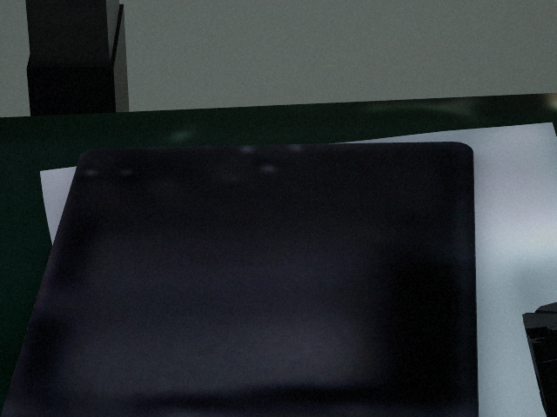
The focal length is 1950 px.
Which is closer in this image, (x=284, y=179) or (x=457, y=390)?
(x=457, y=390)

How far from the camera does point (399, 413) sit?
2.064ft

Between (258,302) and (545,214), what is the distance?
123mm

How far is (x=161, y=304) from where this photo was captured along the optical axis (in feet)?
2.23

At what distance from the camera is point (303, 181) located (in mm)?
745

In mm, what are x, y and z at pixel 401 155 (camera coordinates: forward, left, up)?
(759, -48, 20)

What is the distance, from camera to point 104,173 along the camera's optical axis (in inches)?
29.60

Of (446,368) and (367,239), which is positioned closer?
(446,368)

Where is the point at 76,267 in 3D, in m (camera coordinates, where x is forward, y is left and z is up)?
(0.700, 0.072, -0.021)

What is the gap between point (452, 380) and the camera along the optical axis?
64.2cm

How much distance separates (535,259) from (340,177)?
85 mm

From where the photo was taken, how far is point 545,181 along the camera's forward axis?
2.469 feet

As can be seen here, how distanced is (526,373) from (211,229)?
5.30 inches

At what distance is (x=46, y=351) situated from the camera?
25.94 inches

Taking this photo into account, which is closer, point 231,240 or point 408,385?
point 408,385

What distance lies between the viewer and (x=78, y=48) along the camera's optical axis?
111.6cm

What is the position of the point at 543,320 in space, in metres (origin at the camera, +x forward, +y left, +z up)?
(0.440, -0.060, -0.025)

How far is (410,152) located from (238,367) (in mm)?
148

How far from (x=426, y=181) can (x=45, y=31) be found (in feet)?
1.39

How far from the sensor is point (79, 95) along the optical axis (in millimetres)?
1130

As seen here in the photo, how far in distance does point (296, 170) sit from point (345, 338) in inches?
4.23

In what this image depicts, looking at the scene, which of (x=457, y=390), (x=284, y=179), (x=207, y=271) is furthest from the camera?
(x=284, y=179)

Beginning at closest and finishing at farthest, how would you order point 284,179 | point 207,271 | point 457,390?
1. point 457,390
2. point 207,271
3. point 284,179
